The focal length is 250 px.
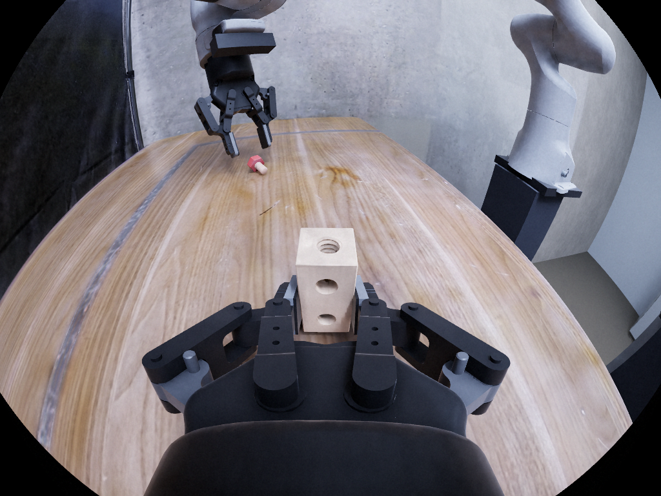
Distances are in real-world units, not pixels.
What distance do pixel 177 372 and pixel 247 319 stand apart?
43 millimetres

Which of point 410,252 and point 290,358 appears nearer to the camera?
point 290,358

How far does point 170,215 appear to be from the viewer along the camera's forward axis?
0.28 metres

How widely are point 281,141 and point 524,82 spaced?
1090 mm

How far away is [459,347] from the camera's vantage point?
0.08 metres

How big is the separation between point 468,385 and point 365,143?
512 millimetres

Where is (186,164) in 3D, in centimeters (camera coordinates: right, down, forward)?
(-29.1, -16.9, 42.7)

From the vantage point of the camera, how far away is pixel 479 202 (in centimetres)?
107.0

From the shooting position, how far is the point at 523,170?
40.3cm

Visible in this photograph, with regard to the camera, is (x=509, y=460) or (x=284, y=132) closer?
(x=509, y=460)

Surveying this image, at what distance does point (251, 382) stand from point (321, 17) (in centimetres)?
89.4

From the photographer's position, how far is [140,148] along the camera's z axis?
0.65 meters

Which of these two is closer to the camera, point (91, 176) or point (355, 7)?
point (91, 176)

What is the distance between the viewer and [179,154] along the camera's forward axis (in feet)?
1.62

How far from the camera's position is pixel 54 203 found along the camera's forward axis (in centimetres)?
28.1

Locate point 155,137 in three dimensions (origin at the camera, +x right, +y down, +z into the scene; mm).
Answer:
(-634, -402, 690)

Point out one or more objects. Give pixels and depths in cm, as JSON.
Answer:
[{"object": "wooden block", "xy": [321, 305], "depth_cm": 13.6}]

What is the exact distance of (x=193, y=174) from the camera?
1.241 feet
